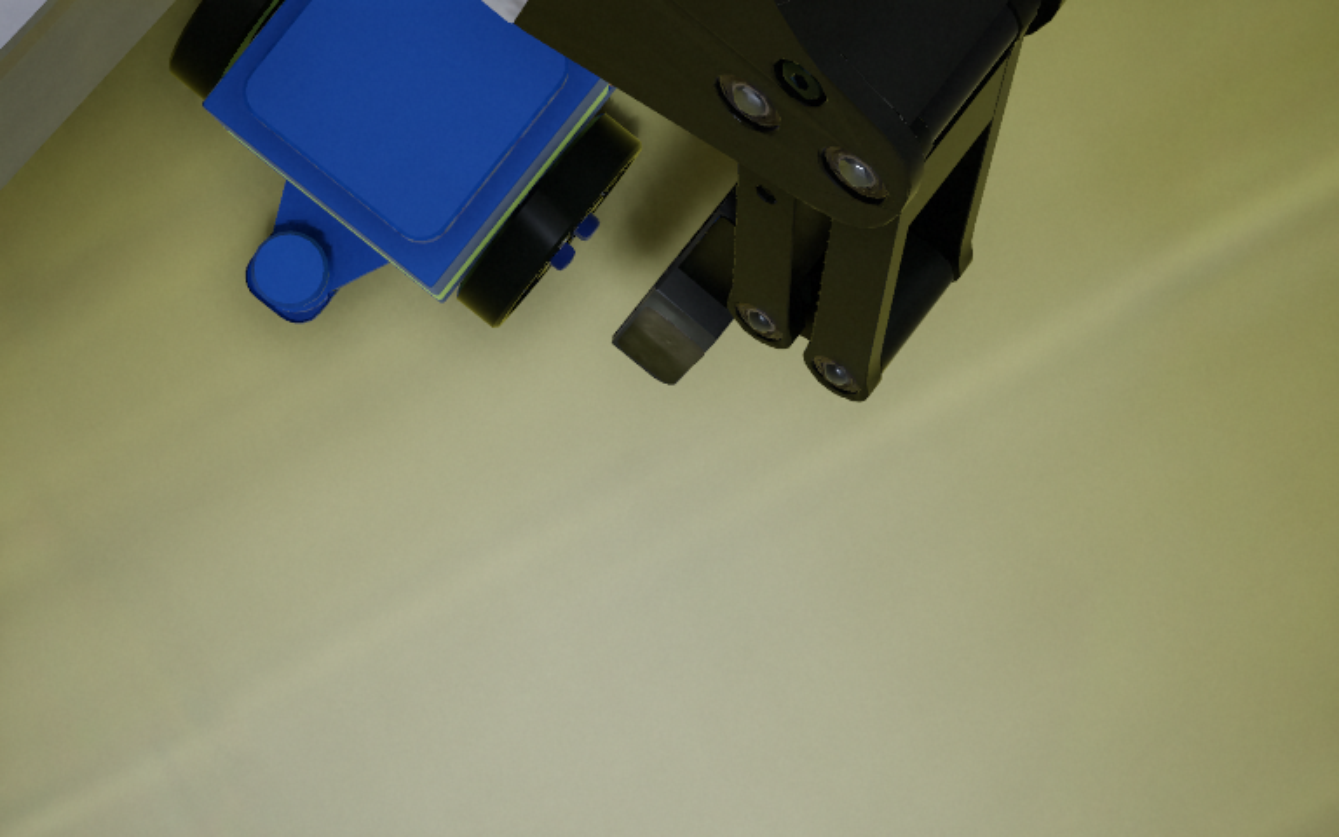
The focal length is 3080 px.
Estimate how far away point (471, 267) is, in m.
0.35
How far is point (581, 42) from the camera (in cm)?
25.2
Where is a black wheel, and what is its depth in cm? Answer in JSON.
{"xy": [583, 166], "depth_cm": 33.6}
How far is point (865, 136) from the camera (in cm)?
23.6
